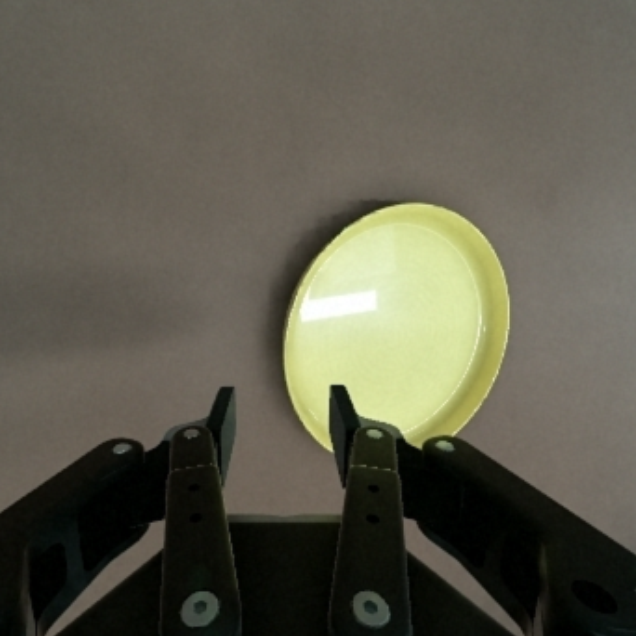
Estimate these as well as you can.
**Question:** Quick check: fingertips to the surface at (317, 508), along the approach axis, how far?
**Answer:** 99 mm

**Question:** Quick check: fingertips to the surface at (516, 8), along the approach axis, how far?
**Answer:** 158 mm

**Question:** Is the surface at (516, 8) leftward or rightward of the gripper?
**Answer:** Right

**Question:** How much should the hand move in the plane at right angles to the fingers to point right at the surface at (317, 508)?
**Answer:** 27 mm to the right and 133 mm down

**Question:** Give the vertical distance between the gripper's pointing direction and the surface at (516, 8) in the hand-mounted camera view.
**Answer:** 224 mm up

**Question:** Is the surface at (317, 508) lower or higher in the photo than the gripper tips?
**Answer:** Lower

